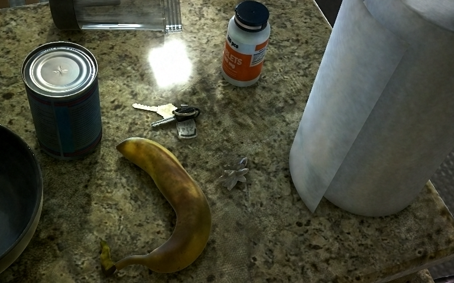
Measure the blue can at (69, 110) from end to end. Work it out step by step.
Physical size: about 13.1 cm
Edges: (52, 42), (82, 157)
Apparent size = sqrt((82 - 52)^2 + (157 - 42)^2) = 119 px
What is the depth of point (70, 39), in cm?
78.3
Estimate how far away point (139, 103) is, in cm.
73.6
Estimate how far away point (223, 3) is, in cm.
85.6
